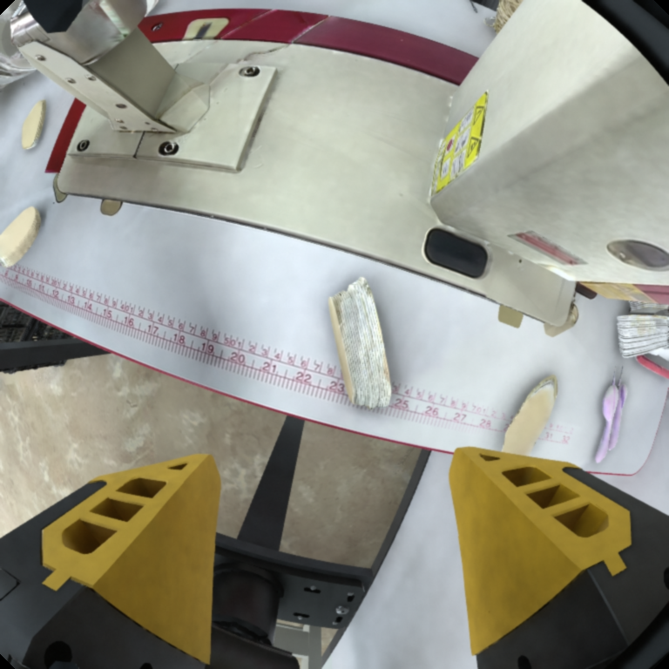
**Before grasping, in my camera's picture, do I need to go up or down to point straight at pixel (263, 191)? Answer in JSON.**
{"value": "up"}

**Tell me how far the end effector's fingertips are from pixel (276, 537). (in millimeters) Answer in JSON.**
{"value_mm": 253}

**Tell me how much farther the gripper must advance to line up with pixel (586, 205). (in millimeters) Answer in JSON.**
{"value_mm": 51}

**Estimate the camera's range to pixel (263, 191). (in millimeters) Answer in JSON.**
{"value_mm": 221}

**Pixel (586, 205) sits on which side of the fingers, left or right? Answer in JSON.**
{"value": "right"}

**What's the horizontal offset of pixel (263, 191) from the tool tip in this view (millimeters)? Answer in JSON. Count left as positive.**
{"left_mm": 51}

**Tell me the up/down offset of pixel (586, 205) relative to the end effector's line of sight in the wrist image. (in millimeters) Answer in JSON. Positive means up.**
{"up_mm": 84}

